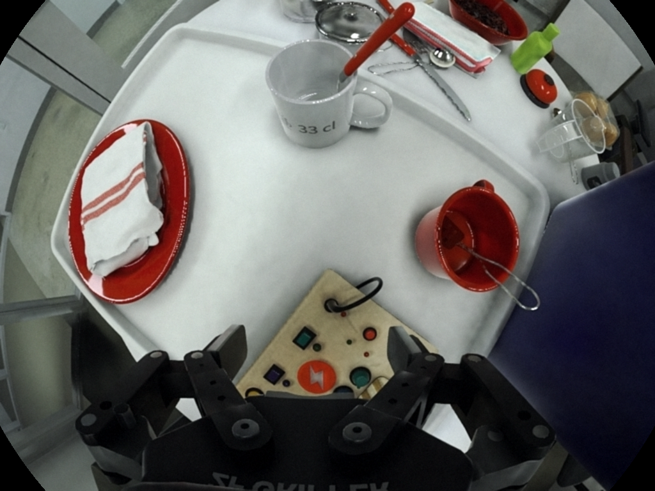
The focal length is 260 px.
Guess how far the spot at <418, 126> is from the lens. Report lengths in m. 0.278 m.
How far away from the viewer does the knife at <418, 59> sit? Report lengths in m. 0.281 m.
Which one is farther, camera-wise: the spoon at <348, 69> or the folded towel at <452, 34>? The folded towel.
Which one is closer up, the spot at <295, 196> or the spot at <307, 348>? The spot at <307, 348>.
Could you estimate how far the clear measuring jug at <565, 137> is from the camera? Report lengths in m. 0.209 m.
